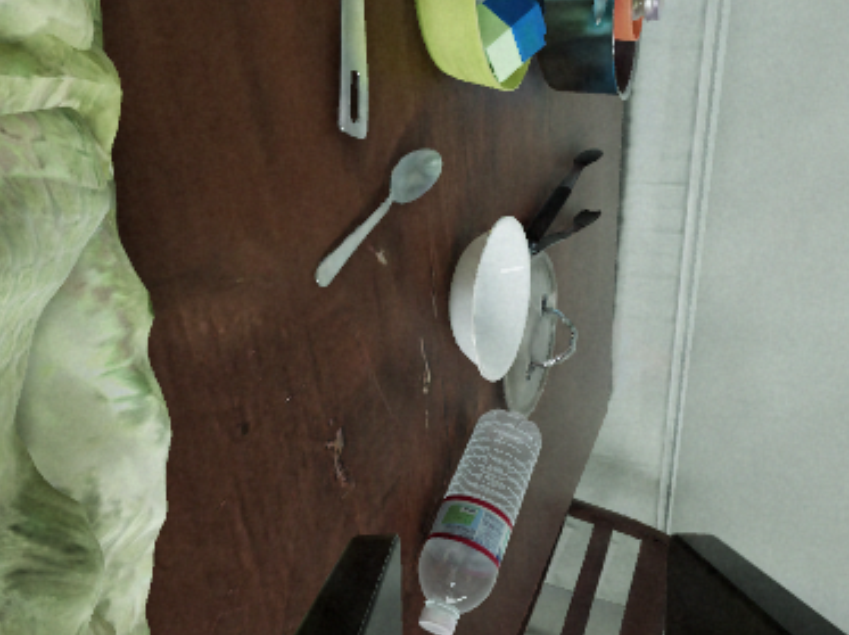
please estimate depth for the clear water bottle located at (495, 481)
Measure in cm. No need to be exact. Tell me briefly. That's 52 cm.
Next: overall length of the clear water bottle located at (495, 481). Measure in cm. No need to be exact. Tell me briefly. Maybe 18 cm.
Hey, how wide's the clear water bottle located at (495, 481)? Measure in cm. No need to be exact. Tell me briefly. Looks like 6 cm.
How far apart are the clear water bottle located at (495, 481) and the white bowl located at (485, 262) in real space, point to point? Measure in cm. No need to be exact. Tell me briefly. 19 cm
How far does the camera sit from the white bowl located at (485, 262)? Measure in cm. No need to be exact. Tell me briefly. It's 55 cm away.
